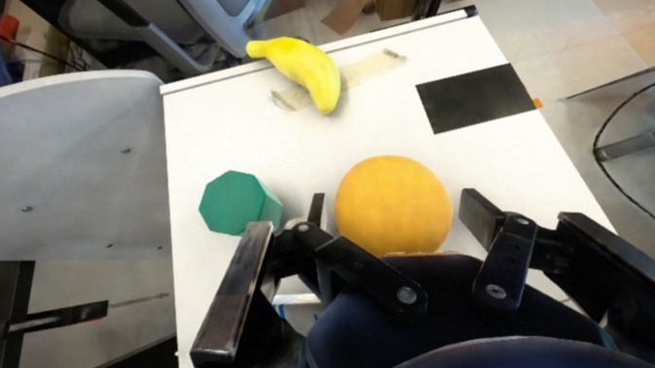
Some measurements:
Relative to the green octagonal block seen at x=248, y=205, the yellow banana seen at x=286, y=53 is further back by 0.043m.
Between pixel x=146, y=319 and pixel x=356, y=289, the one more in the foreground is pixel x=356, y=289.
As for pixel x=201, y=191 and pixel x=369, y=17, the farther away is pixel x=369, y=17.
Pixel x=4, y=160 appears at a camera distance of 0.209m.
